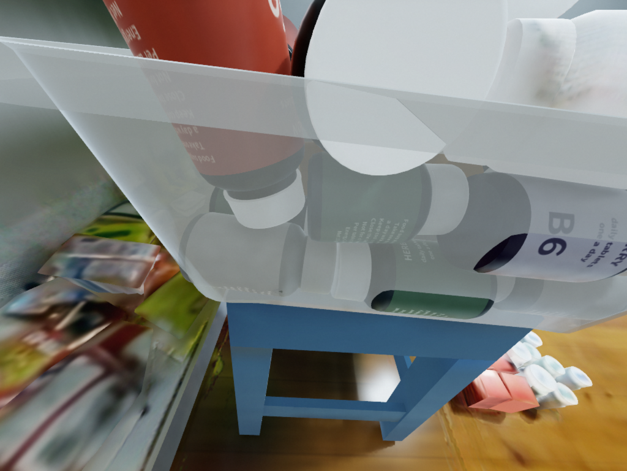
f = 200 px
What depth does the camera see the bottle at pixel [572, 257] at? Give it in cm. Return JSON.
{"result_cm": 8.2}
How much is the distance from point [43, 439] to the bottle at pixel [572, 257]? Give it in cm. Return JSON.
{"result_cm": 48.5}
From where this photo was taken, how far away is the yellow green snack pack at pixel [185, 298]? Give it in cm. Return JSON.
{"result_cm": 36.2}
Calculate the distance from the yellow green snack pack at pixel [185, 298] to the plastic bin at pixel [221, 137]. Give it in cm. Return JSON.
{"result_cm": 39.5}
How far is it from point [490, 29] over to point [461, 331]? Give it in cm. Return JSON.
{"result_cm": 20.0}
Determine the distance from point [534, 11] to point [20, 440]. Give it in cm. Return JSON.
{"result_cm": 58.1}
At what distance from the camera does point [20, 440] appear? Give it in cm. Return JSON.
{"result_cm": 22.0}
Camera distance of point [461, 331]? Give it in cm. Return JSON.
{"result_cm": 16.9}
